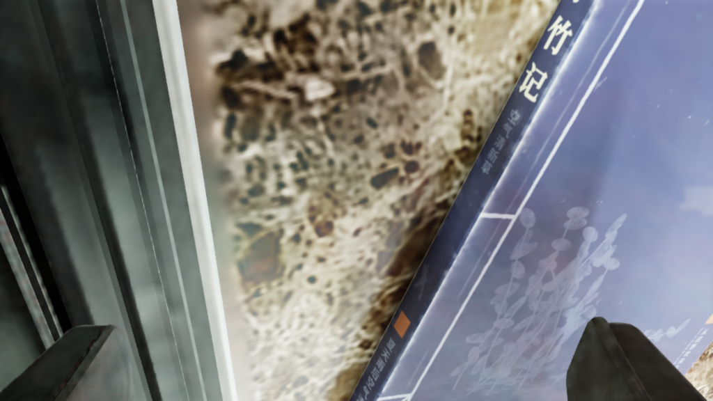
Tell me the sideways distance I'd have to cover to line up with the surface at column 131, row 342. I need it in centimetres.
Left 4.6 centimetres.
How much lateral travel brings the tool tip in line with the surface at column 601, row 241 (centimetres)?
Right 5.7 centimetres.
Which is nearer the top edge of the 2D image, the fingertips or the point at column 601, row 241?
The point at column 601, row 241.
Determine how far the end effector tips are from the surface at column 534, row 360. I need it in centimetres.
8.8 centimetres.
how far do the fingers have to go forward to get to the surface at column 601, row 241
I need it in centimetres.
5.0 centimetres.
